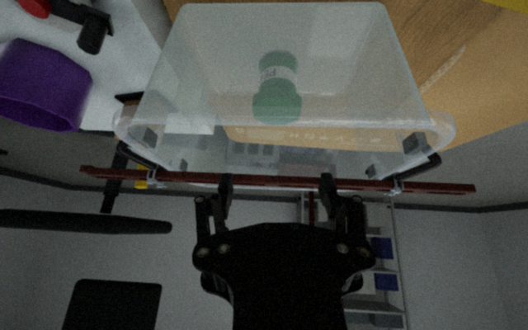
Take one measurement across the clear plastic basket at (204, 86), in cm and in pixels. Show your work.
True size ~ 18.2 cm
Edge pixels: (277, 189), (283, 2)
Apparent size = sqrt((283 - 277)**2 + (189 - 2)**2) = 187 px
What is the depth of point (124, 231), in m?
0.673
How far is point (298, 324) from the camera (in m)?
0.078
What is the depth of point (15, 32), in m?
0.234
